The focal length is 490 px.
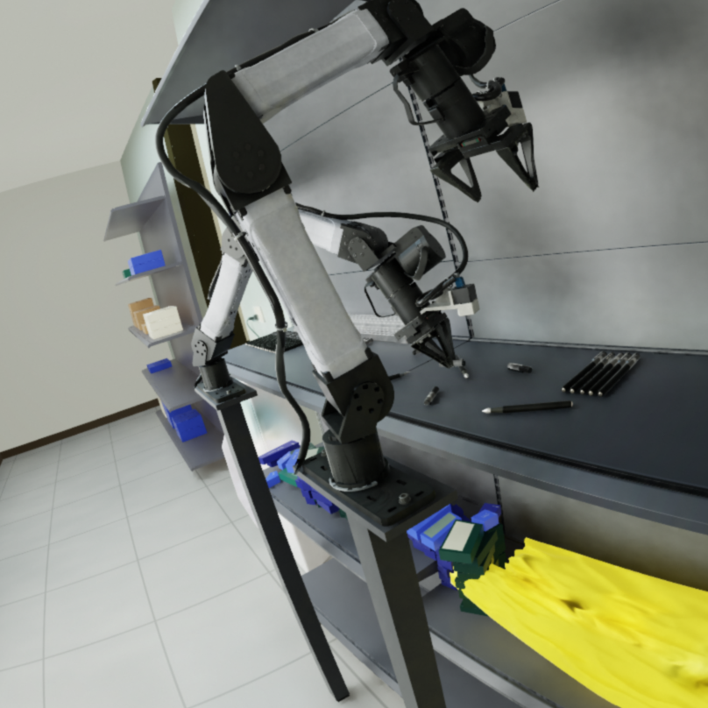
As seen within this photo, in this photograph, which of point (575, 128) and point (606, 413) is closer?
point (606, 413)

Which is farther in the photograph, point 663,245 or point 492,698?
point 492,698

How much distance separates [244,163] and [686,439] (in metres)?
0.560

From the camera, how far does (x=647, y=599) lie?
2.352 ft

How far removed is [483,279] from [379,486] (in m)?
0.616

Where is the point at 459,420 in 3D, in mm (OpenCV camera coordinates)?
(157, 100, 715)

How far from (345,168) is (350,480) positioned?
3.129 feet

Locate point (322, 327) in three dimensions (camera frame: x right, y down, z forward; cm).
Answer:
(-3.1, -2.7, 49.0)

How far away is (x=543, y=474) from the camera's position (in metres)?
0.529

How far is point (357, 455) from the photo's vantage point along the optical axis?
0.522 metres

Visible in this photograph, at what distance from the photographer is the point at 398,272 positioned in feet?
2.654

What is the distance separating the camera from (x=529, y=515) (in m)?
1.125

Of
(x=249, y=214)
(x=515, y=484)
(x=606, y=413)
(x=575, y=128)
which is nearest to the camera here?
(x=249, y=214)

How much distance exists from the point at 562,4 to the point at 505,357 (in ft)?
2.138

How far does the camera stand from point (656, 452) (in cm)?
47.0

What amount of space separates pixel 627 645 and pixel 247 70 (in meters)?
1.023

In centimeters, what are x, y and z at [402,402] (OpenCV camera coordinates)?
(8.4, 8.5, 84.3)

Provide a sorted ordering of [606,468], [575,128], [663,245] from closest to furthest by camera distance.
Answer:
[606,468] < [663,245] < [575,128]

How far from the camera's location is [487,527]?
3.199 feet

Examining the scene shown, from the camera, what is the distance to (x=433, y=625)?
0.982 metres

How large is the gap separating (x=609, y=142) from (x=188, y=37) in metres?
0.925

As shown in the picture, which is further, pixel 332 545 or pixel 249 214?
pixel 332 545

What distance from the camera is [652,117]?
58.1cm
